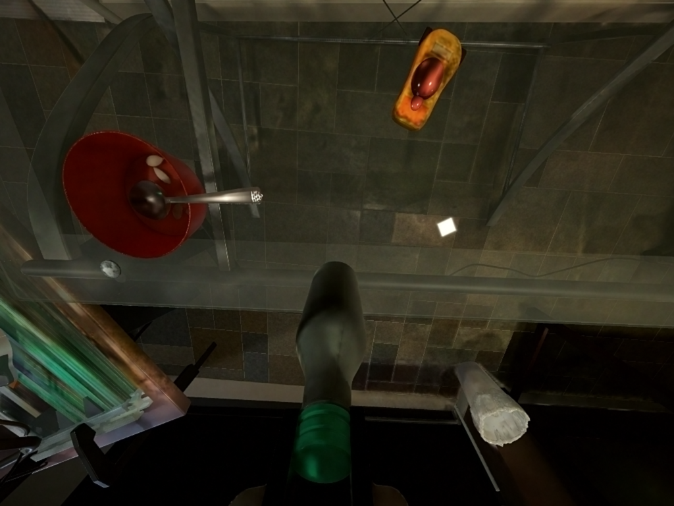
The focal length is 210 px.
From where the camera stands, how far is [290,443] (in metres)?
0.083

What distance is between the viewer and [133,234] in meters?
0.241

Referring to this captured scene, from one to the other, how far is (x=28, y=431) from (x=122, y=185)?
20.26 inches

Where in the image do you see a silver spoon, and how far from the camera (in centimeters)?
(145,204), 24.8 centimeters

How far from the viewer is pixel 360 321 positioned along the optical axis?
0.471 feet

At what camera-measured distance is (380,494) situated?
7.2cm

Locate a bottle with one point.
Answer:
(320,337)

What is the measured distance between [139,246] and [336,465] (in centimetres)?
28.1

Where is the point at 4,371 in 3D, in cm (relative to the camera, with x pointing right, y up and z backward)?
(-48.1, -17.2, -30.5)

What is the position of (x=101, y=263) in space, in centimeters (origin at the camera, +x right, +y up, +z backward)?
(-30.9, -1.4, -27.7)

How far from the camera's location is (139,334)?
101.7 cm

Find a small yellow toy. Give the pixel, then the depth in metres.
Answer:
(412, 112), 0.198 metres

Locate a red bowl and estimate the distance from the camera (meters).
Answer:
(110,163), 0.220 meters

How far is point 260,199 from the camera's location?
0.173m

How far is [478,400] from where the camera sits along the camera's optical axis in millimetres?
1024

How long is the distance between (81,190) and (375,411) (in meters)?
1.730

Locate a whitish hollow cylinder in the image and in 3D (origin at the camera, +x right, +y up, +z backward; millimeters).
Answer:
(501, 427), at (833, -883, -1063)

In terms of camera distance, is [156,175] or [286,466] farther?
[156,175]

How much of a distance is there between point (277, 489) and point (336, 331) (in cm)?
6.8

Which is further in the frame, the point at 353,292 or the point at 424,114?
the point at 424,114

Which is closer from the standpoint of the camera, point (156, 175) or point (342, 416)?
point (342, 416)

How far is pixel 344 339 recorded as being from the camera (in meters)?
0.125
